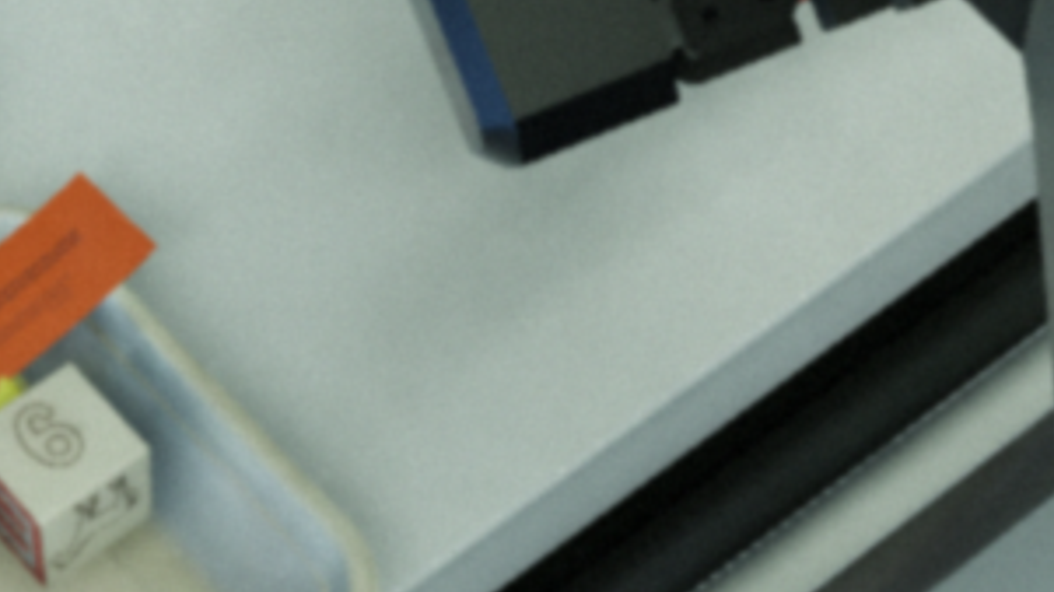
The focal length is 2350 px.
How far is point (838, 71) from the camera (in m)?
0.573
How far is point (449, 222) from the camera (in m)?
0.566
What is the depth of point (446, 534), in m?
0.527
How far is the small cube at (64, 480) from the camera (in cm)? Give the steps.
Actual size: about 3.9 cm
Endpoints: (9, 403), (108, 542)
Apparent size = sqrt((108 - 9)^2 + (542 - 403)^2) = 171 px
Depth = focal length * actual size / apparent size = 2350 * 3.9 / 171 = 53.6 cm
